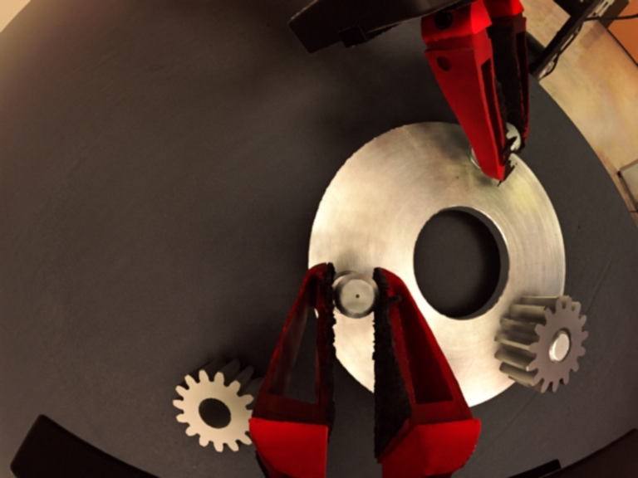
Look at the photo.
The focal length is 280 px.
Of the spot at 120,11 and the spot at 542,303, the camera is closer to the spot at 542,303.
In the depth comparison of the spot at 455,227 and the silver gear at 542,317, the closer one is the silver gear at 542,317.
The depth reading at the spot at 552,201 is 0.145 m.
